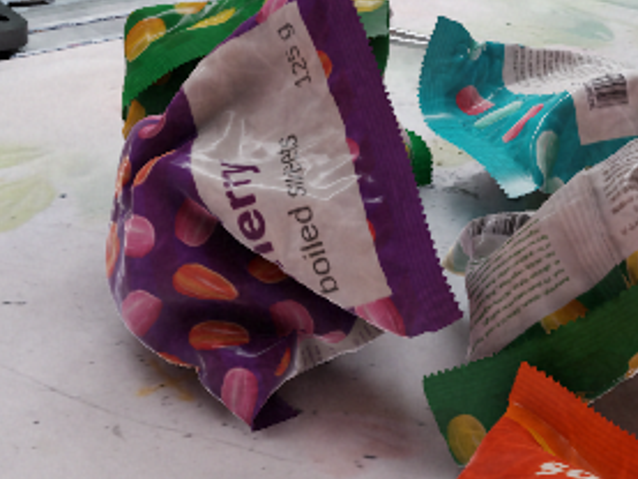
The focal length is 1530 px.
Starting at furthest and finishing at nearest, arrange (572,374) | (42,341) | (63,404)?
1. (42,341)
2. (63,404)
3. (572,374)

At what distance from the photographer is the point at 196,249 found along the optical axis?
1.584ft

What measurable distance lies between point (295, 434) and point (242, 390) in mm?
21

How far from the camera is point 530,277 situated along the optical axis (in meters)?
0.445

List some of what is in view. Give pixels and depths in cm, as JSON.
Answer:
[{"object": "purple snack bag", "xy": [279, 261], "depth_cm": 46.6}]

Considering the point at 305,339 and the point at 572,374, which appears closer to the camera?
the point at 572,374

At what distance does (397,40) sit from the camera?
0.762 metres

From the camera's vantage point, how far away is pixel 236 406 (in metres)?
0.478

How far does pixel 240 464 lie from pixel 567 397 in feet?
0.337

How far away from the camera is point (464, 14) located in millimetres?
817

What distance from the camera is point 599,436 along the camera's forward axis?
16.11 inches

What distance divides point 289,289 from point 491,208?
0.512 feet

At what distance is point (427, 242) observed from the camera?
447mm

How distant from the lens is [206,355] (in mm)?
481

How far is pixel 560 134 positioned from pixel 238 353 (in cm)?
16.3

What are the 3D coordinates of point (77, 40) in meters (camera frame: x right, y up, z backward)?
(-0.124, 0.102, -0.774)

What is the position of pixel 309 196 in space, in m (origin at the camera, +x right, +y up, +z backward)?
(-0.003, 0.013, -0.462)
